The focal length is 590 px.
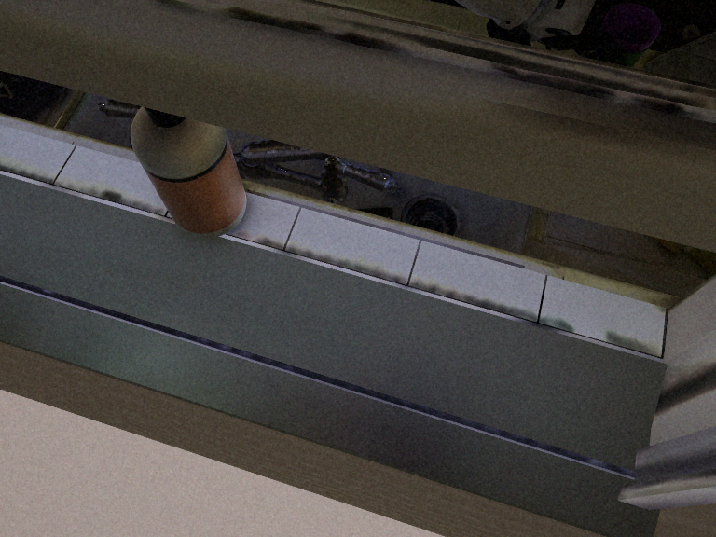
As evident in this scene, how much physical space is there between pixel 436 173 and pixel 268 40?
9.7cm

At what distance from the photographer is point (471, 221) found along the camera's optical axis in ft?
3.423

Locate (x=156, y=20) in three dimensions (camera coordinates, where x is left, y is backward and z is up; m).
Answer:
(0.085, -0.248, 0.104)

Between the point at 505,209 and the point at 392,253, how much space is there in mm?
560

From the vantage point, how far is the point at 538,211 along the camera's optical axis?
844 mm

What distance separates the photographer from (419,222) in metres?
1.087

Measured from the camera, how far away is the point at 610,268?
79.7cm

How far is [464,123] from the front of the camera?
0.246 metres

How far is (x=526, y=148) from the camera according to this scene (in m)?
0.248

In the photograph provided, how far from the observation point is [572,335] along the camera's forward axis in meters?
0.480

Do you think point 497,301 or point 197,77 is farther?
point 497,301

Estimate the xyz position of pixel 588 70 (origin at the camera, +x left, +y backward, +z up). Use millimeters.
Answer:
(-90, -230, 77)

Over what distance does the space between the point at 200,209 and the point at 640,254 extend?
0.620 metres

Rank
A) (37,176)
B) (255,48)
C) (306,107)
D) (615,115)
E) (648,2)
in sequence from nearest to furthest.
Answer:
(615,115)
(255,48)
(306,107)
(37,176)
(648,2)

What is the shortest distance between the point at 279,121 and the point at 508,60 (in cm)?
11.1

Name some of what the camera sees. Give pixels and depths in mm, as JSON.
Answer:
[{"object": "soap bottle", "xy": [186, 172], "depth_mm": 415}, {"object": "faucet", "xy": [332, 164], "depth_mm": 637}, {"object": "purple cup", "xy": [626, 32], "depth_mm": 882}]

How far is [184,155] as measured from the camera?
15.90 inches

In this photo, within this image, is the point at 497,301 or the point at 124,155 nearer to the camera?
the point at 497,301
